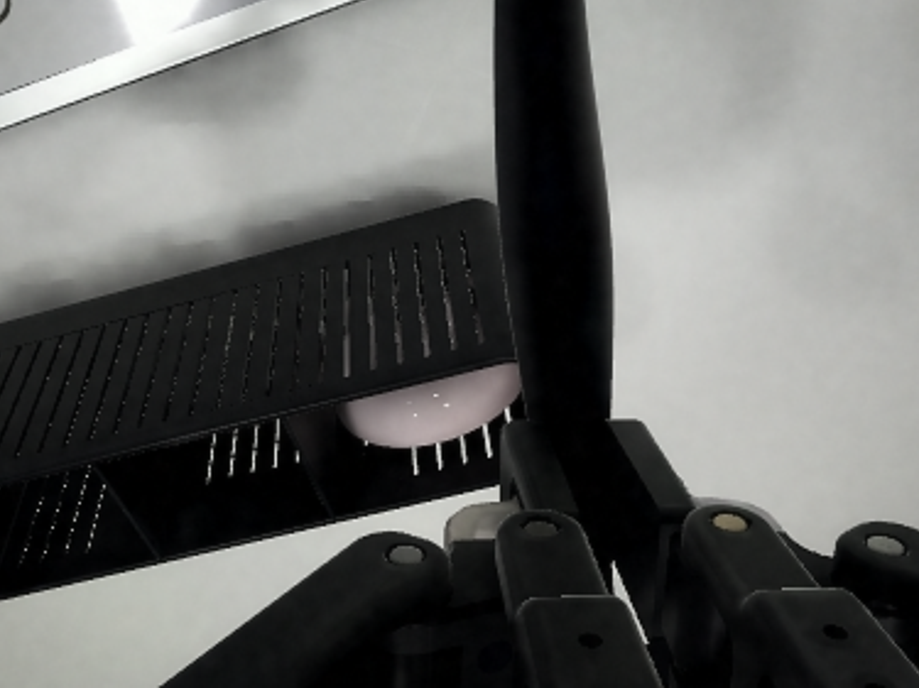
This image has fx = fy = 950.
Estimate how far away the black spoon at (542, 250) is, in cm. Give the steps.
Actual size: about 2.1 cm
Opposite edges: (502, 254), (612, 245)
Size in pixels = sqrt((612 - 502)^2 + (254 - 245)^2) = 110 px
Depth = focal length * actual size / size in pixels = 950 * 2.1 / 110 = 18.1 cm
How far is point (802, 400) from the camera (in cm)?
50.8
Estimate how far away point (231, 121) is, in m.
0.38
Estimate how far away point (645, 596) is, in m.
0.14
